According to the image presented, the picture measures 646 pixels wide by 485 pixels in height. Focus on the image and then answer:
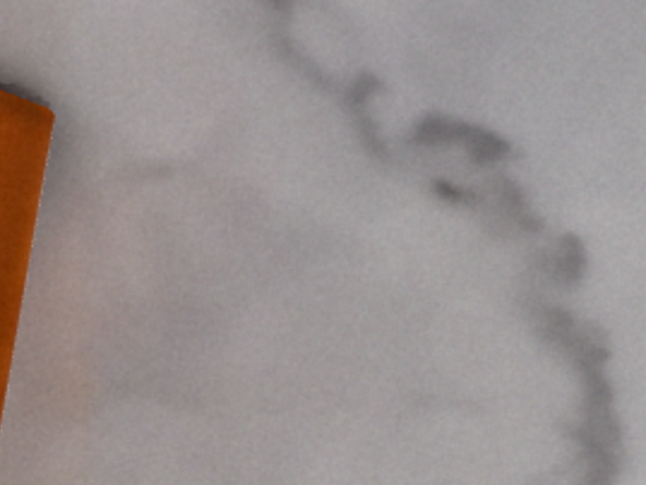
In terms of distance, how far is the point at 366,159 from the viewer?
0.258 metres

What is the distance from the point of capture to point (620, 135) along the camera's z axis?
255mm

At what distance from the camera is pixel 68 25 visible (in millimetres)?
238

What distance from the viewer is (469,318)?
286mm

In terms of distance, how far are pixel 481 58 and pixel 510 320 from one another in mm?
63

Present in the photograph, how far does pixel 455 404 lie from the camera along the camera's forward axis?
30.3cm

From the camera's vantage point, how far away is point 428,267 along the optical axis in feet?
0.906

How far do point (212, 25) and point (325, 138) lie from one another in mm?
29

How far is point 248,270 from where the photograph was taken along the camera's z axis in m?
0.276

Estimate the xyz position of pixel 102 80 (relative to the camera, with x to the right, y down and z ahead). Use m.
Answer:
(-0.036, -0.026, 0.246)

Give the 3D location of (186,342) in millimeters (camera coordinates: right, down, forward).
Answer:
(-26, 19, 289)

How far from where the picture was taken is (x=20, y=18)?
0.777 ft

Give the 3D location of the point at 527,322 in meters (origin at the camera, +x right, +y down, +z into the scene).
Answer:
(0.039, 0.015, 0.287)

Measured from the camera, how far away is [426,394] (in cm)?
30.1
